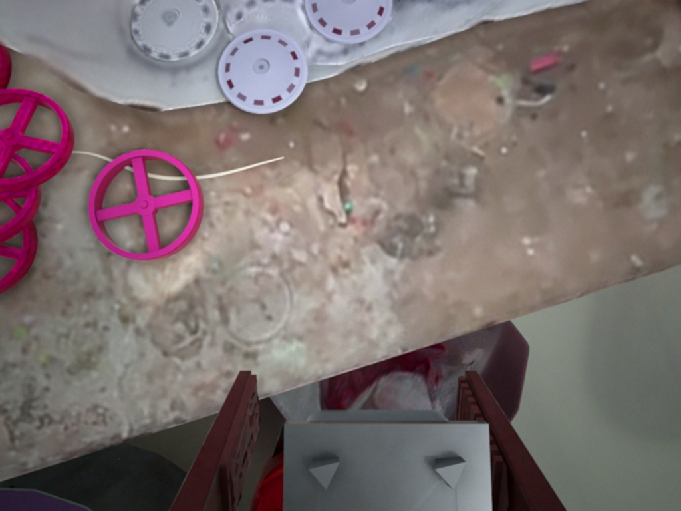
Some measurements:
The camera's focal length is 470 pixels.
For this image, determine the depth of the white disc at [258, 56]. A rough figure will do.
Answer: I'd estimate 27 centimeters.
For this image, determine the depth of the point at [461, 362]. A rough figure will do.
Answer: I'd estimate 71 centimeters.
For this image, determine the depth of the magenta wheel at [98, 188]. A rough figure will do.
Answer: I'd estimate 27 centimeters.
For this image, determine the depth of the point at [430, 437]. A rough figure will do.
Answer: I'd estimate 6 centimeters.
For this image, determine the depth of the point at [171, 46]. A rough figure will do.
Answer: I'd estimate 27 centimeters.
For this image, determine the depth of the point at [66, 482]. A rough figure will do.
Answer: I'd estimate 68 centimeters.
